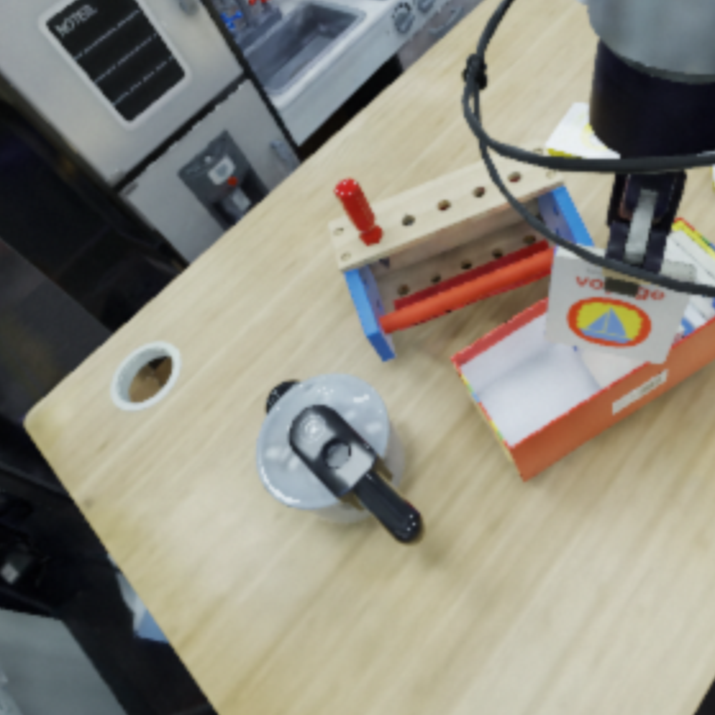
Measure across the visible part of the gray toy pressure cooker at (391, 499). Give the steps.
Actual size ≈ 6.7 cm
Endpoints: (363, 476), (425, 528)
Size in pixels = √((425 - 363)² + (528 - 476)²) = 81 px
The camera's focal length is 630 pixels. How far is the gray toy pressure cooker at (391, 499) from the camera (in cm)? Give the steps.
Distance from the camera = focal length × actual size / size in pixels = 630 × 6.7 / 81 = 52.1 cm
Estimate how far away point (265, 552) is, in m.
0.626
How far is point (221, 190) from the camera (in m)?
1.063
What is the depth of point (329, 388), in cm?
60.5
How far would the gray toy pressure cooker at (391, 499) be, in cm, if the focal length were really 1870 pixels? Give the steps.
Distance from the camera = focal length × actual size / size in pixels = 1870 × 6.7 / 81 = 154.7 cm
